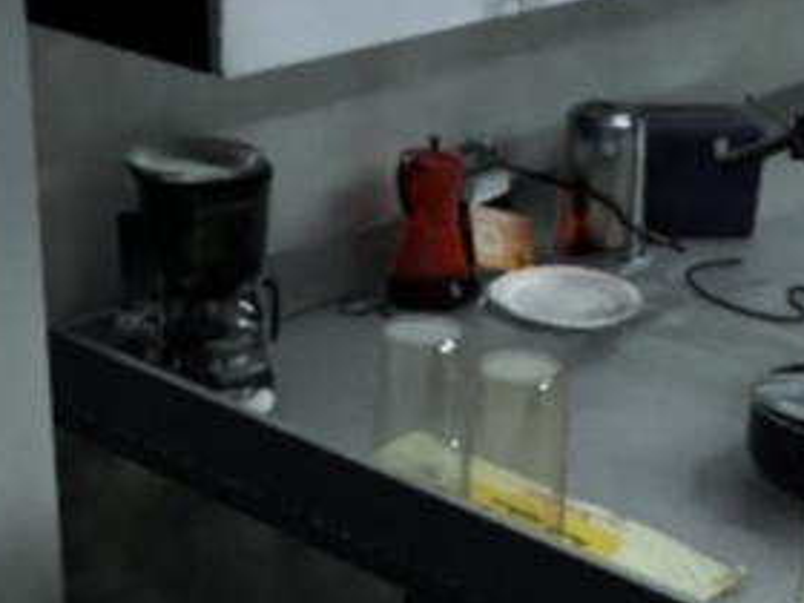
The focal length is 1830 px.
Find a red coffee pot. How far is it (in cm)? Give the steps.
Pixel: (423, 208)
Opposite edges: (427, 147), (427, 284)
Apparent size = 284 − 147 = 137 px
Physical size ≈ 19.9 cm
Depth = focal length × physical size ÷ apparent size = 1830 × 19.9 ÷ 137 = 265.8 cm
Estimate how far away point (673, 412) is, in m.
2.489
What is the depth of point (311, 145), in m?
2.637
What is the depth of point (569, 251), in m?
2.920
